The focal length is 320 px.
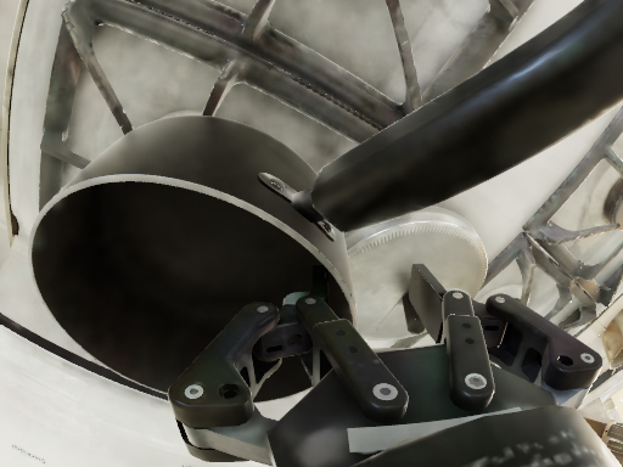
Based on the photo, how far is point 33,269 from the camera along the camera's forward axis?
0.415 ft

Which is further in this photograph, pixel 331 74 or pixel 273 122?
pixel 273 122

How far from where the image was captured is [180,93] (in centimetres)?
21.3

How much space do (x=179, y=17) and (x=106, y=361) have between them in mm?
229

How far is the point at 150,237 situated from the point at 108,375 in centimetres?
17.4

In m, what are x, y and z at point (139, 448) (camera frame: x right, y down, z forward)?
(-0.134, 0.168, 0.189)

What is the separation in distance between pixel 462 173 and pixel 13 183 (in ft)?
1.128

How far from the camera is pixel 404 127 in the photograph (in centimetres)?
8.1

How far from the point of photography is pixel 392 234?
0.219 meters

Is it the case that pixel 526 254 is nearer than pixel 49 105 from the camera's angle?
No

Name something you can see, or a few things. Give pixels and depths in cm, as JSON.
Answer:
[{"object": "burner grate", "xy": [546, 231], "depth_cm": 24.2}]

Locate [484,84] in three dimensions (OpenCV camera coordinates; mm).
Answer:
(41, -35, 63)

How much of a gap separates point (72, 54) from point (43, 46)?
36 mm

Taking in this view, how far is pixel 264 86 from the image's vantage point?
179mm

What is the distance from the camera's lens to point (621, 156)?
23.6 cm

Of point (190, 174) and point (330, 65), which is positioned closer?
point (190, 174)

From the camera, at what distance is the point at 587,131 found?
196 mm

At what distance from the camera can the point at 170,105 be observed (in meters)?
0.218
